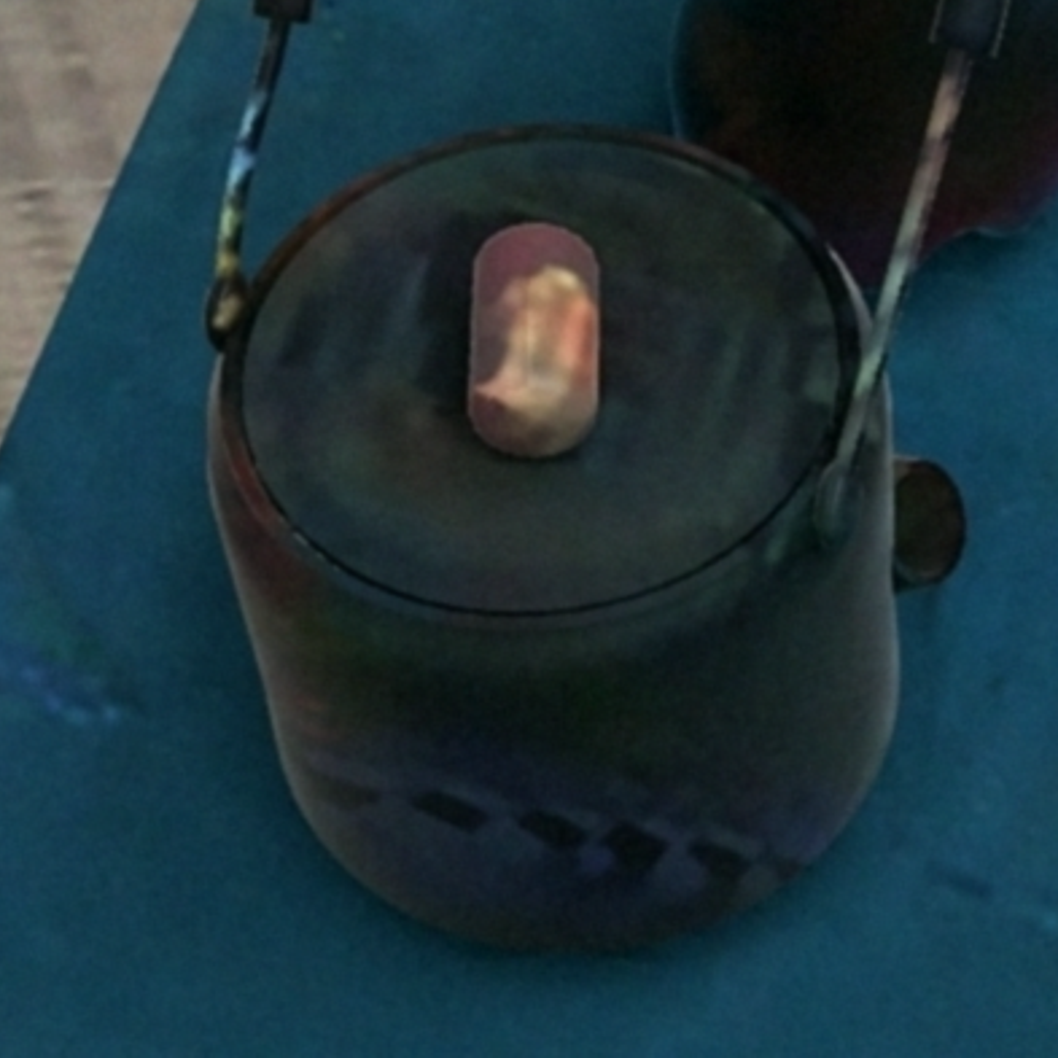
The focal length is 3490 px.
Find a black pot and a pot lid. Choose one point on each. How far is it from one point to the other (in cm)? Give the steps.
Black pot: at (561, 763), depth ≈ 37.7 cm
Pot lid: at (558, 440), depth ≈ 36.6 cm
Difference in the image plane ≈ 3.5 cm
Depth difference = 37.7 - 36.6 = 1.1 cm
Total distance = sqrt(difference in the image plane^2 + depth difference^2) = sqrt(3.5^2 + 1.1^2) = 3.7 cm
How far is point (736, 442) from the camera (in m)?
0.37
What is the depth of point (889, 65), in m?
0.44
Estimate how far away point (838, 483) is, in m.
0.36
